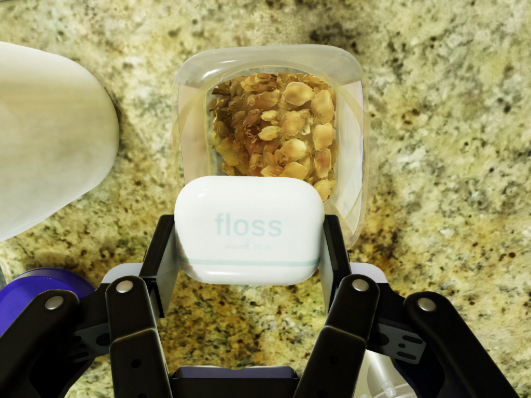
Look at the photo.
sideways move to the golden-yellow food at (293, 145) (cm; use signs: + is left) = -3
the golden-yellow food at (293, 145) ahead of fingertips along the gripper's pointing direction (cm) = 14
